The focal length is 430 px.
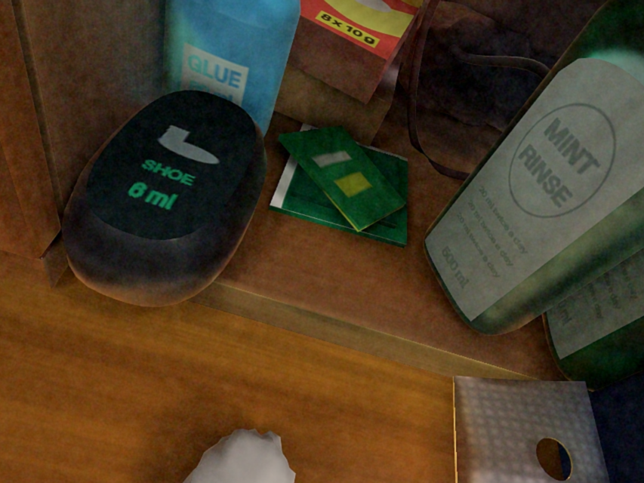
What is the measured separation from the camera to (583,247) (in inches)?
6.84

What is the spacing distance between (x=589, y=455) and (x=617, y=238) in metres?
0.101

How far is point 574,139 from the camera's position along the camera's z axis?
168 millimetres

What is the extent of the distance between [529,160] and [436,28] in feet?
0.625

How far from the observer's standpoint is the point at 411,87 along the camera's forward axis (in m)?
0.305

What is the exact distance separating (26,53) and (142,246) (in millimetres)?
71

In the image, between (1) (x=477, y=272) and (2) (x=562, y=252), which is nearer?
(2) (x=562, y=252)

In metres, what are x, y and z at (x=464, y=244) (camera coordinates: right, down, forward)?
(0.074, 0.002, 0.224)

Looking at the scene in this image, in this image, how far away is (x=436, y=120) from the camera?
0.360 m

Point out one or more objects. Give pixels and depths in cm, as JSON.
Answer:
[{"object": "black oval container", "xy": [142, 252], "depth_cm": 16.4}, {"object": "green packet", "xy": [350, 204], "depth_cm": 24.8}]

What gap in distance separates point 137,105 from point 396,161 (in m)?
0.162

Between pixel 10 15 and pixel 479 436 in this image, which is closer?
pixel 10 15

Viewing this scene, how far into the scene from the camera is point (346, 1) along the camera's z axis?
272 millimetres

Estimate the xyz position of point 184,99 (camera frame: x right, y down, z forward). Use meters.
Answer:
(-0.069, -0.071, 0.219)

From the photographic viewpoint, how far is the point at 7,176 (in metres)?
0.144

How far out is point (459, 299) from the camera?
0.232 metres

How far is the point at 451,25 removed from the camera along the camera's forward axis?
336mm

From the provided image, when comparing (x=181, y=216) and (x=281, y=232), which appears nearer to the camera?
(x=181, y=216)
